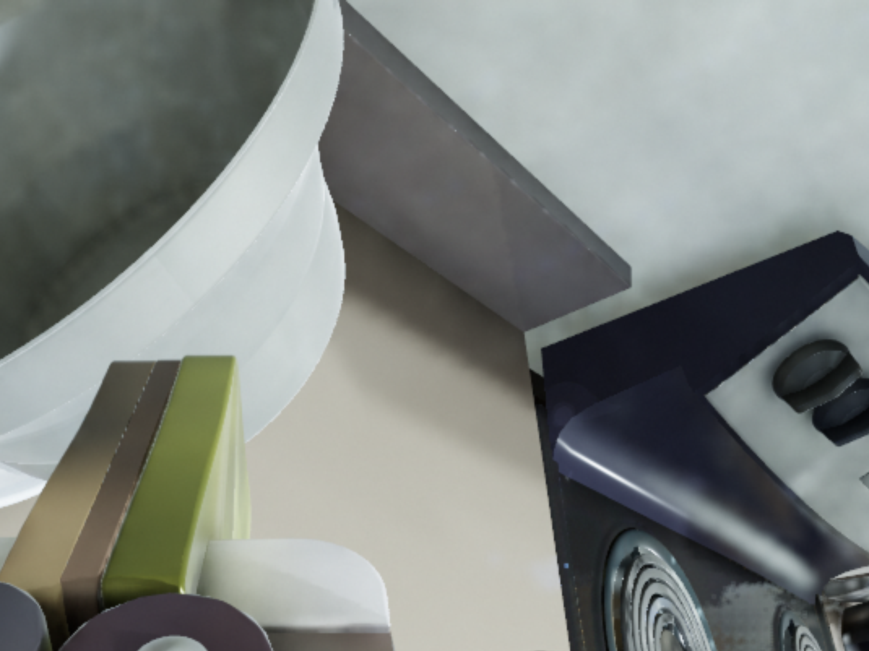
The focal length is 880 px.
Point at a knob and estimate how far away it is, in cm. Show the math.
Position in the image: (801, 387)
Edge pixels: (781, 400), (847, 348)
Size in pixels = sqrt((847 - 781)^2 + (400 - 348)^2) = 84 px
True size ≈ 5.8 cm
Depth = focal length * true size / size in pixels = 880 * 5.8 / 84 = 60.8 cm
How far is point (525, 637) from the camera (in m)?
0.600
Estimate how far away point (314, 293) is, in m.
0.277
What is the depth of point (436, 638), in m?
0.523
